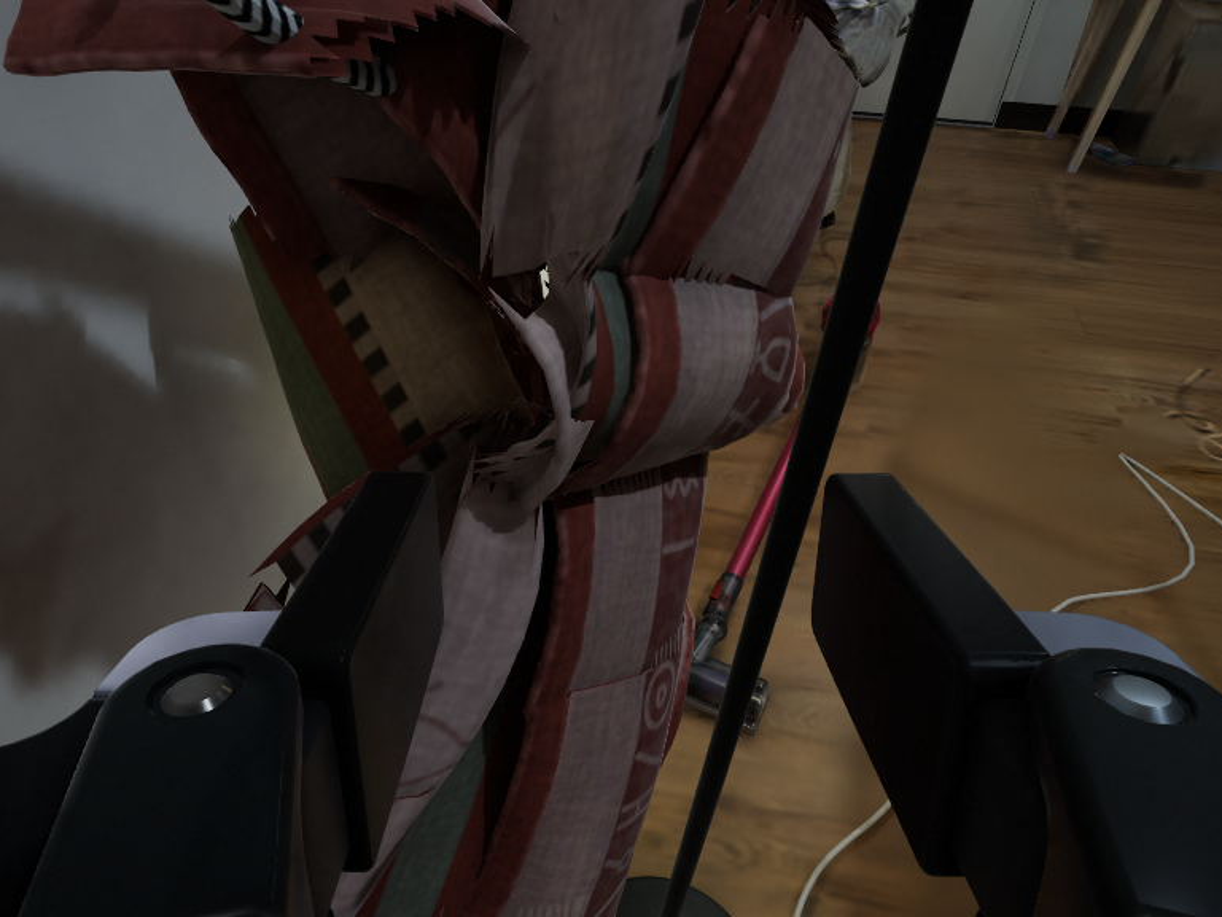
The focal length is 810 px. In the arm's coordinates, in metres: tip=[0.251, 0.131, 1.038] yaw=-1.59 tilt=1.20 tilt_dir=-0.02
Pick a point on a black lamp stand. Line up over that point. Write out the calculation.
Black lamp stand: at (867, 241)
Spot straight below the gripper: below the picture
Offset right in the picture ≈ 0.112 m
Offset up in the picture ≈ 0.242 m
Picture right, in the arm's axes = (cos(yaw), sin(yaw)) = (cos(-1.59), sin(-1.59)) = (-0.019, -1.000)
Picture up, in the arm's axes = (-sin(yaw), cos(yaw)) = (1.000, -0.019)
Move = offset right × picture right + offset up × picture up = 0.112 × (-0.019, -1.000) + 0.242 × (1.000, -0.019) = (0.240, -0.117) m
Target = tip + move = (0.251, 0.131) + (0.240, -0.117) = (0.491, 0.014) m
Distance to move = √(0.240² + (-0.117)²) = 0.267 m
Lined up to begin with (within 0.02 m)? 0.267 ≥ 0.02, so no
